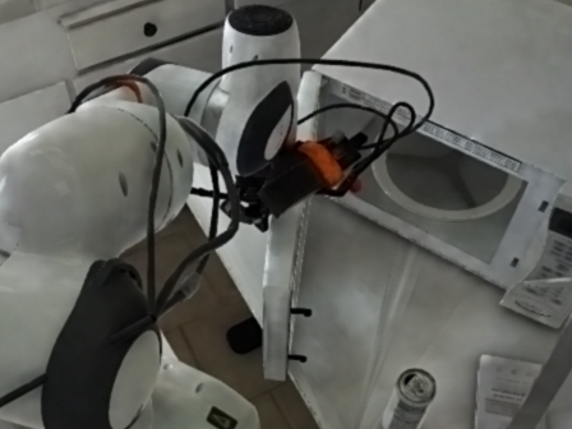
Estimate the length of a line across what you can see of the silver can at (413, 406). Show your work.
Real size ≈ 5.6 cm
Endpoints: (390, 396), (427, 412)
Apparent size = √((427 − 390)² + (412 − 396)²) = 40 px
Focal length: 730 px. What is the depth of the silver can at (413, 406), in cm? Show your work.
Depth = focal length × real size / apparent size = 730 × 5.6 / 40 = 102.2 cm
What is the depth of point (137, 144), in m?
0.516
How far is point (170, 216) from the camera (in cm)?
57.2
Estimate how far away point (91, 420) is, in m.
0.437
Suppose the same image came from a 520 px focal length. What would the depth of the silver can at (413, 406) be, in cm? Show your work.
Depth = focal length × real size / apparent size = 520 × 5.6 / 40 = 72.8 cm
